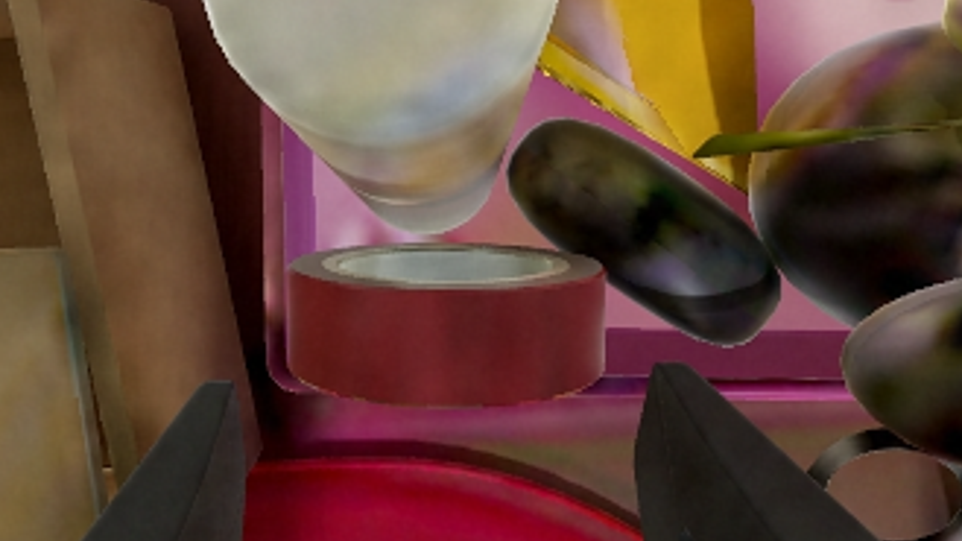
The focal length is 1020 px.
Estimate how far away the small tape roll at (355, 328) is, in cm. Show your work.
True span: about 3.6 cm
Edge pixels: (286, 326), (605, 326)
Span in the image = 605 - 286 = 319 px
Depth = focal length * true span / span in the image = 1020 * 3.6 / 319 = 11.5 cm
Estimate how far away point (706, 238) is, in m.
0.12
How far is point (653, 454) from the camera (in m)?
0.09
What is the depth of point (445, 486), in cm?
14.9
